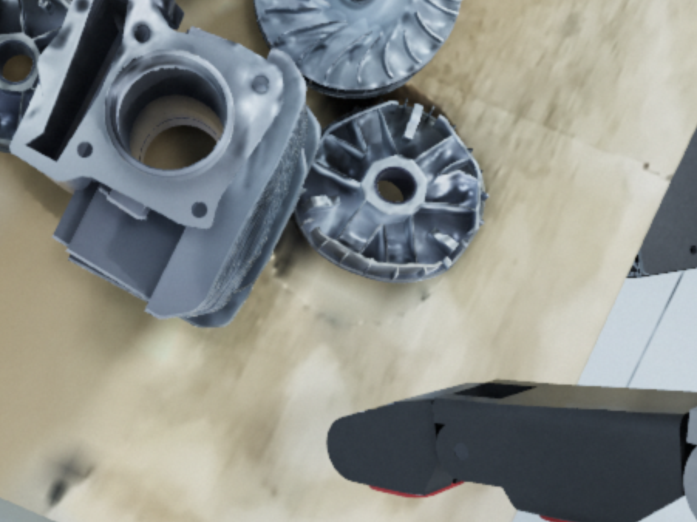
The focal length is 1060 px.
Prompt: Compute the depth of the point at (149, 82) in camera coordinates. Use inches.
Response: ~20.3 in

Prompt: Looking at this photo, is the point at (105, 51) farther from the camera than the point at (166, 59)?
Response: yep

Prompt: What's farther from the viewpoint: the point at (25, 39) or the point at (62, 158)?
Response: the point at (25, 39)

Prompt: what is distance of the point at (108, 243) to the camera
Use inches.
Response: ~21.0 in

